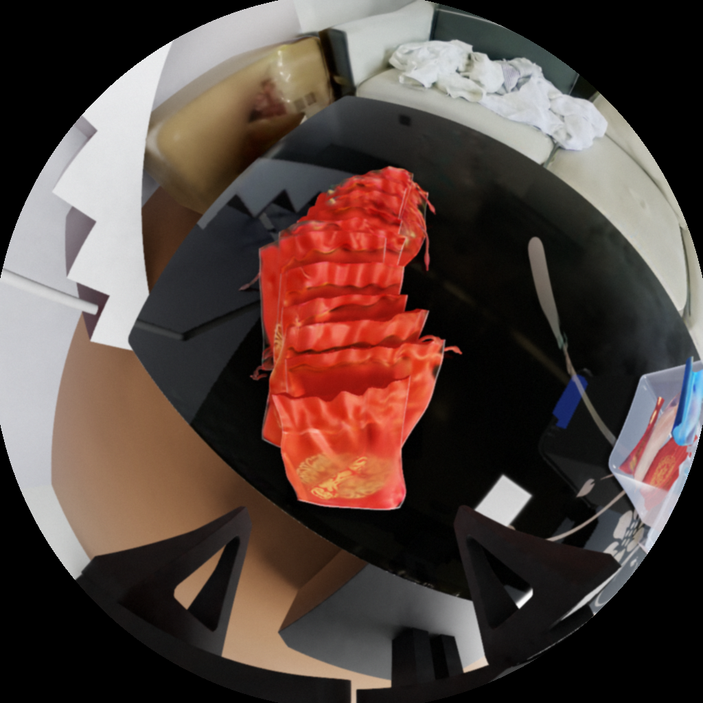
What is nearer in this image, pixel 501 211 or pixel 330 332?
pixel 330 332

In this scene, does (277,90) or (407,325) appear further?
(277,90)

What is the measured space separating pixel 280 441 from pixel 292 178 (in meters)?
0.322

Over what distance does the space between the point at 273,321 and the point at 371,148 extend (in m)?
0.284

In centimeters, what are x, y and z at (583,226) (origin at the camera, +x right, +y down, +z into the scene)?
(34.1, -18.3, 21.4)

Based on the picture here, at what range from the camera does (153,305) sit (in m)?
0.270

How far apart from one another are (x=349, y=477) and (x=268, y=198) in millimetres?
333

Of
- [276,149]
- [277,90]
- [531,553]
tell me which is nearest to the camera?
[531,553]

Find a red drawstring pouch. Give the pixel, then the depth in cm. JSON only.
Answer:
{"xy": [364, 443], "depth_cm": 17.2}

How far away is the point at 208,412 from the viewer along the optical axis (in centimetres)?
23.5

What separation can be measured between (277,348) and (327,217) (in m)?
0.119

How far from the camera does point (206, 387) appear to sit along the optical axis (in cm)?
24.0

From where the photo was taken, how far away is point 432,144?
0.258 m

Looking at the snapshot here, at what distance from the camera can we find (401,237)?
0.183 metres

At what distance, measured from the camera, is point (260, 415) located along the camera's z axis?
0.228m

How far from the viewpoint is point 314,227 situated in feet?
0.553

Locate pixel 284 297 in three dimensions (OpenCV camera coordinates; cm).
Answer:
(-5.2, -4.2, 18.3)

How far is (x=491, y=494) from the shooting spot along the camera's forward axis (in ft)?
0.620
